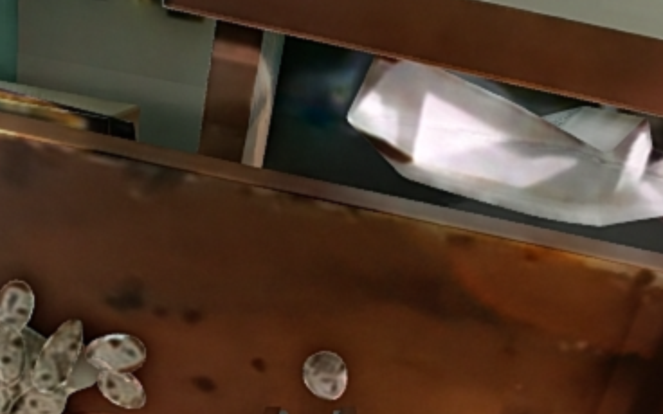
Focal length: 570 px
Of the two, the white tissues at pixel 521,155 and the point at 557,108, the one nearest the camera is the white tissues at pixel 521,155.
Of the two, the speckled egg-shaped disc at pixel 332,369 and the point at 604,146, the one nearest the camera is the speckled egg-shaped disc at pixel 332,369.
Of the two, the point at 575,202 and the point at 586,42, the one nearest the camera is the point at 586,42.
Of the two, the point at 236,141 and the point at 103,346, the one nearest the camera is the point at 103,346.
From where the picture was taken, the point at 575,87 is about 16.9cm away.
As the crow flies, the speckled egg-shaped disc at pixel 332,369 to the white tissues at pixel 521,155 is 12.4cm.
